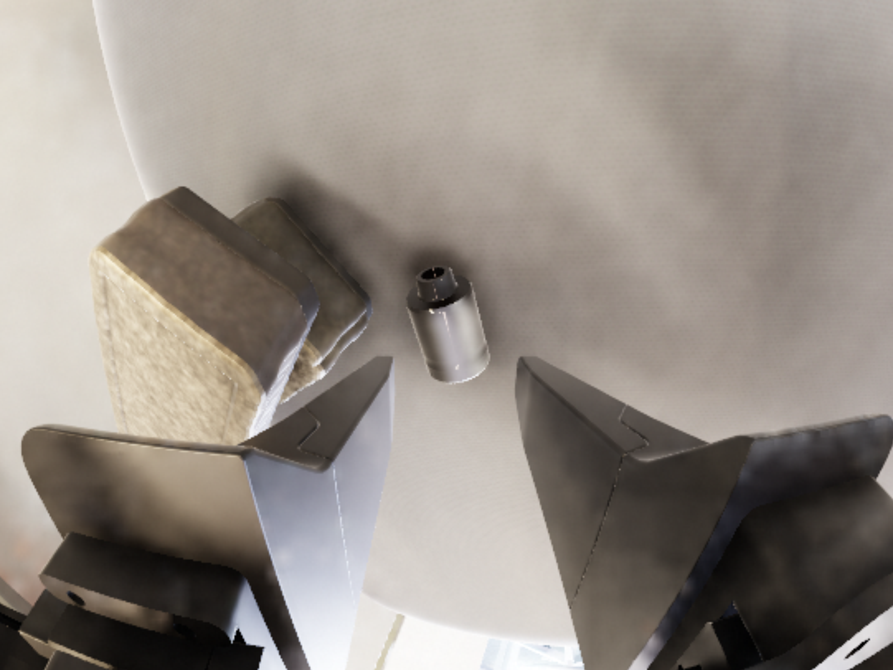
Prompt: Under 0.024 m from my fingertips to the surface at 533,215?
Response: No.

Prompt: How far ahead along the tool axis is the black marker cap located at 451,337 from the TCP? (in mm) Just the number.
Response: 11

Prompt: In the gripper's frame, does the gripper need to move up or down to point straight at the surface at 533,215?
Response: up

